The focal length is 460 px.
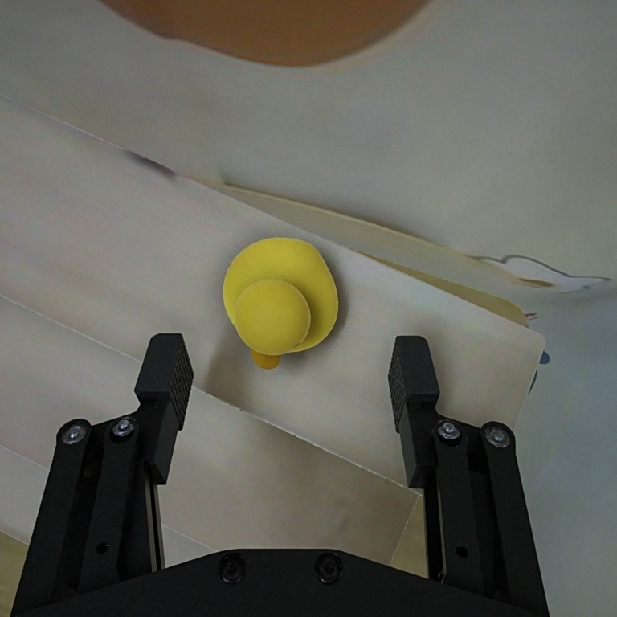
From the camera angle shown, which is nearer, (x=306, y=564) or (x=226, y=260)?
(x=306, y=564)

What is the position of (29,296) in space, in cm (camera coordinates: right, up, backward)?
(-9.2, 0.4, -15.2)

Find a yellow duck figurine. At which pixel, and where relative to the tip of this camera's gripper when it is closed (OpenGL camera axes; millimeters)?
(259,300), offset (-7, 17, 5)

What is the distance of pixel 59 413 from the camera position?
0.204 meters

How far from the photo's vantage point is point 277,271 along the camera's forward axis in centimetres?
13.2

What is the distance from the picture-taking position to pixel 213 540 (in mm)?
199

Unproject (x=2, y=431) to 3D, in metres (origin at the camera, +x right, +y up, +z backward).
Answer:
(-0.135, -0.054, -0.203)

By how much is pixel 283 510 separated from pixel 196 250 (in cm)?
12.1

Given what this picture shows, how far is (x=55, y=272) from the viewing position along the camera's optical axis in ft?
0.501

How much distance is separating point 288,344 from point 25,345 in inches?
5.94

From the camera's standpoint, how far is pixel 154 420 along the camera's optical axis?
0.341 ft

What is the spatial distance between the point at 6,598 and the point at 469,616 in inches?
13.72

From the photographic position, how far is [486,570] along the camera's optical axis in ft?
0.269

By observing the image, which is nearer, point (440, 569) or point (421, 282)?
point (440, 569)

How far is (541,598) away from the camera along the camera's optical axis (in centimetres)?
7.7

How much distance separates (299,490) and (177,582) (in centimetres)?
13.2

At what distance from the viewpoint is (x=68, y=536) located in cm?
8.5
